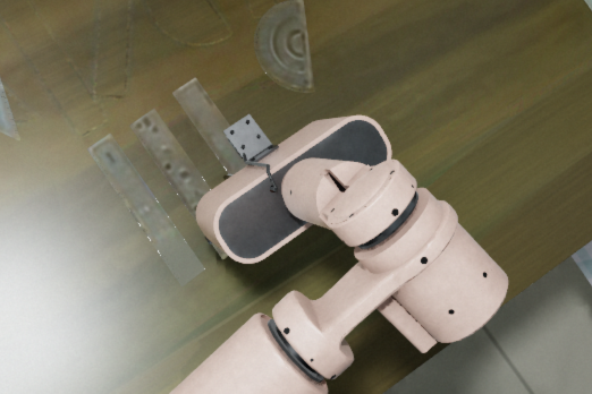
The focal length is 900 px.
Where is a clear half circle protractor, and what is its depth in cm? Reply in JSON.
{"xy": [292, 45], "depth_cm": 94.2}
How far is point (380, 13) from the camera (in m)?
0.981
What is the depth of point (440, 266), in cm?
51.9
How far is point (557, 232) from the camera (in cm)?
95.6
